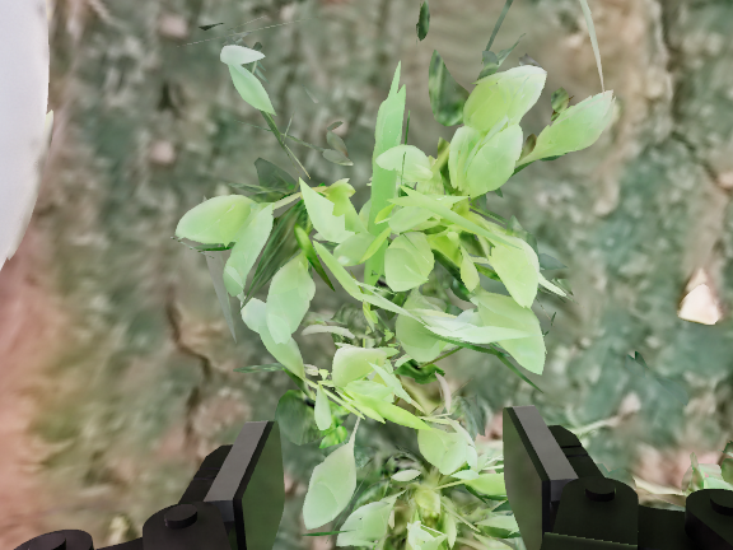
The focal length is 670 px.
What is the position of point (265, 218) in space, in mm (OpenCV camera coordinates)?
(-32, -18, 216)

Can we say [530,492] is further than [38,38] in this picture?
No

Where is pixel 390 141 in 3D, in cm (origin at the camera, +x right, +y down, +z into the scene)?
(0.7, -4.1, 20.6)

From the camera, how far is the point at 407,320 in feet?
0.712

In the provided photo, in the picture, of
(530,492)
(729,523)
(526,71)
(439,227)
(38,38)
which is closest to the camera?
(729,523)

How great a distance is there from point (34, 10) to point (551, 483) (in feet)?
0.464

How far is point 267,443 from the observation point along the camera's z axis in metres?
0.141

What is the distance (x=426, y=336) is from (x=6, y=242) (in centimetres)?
11.6

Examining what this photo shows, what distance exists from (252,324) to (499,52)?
0.129 metres

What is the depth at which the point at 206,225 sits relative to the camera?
21.2 cm

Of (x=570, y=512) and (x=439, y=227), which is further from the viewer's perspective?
(x=439, y=227)

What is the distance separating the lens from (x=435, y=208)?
142 millimetres

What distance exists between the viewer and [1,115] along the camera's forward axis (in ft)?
0.476

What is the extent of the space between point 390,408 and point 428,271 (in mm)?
50

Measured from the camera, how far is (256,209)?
22.5 cm

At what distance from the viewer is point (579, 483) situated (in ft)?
0.365

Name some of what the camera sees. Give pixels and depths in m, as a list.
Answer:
- pale shard (703, 304): 0.235 m
- green weed (323, 416): 0.221 m

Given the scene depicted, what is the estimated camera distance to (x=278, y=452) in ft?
0.496
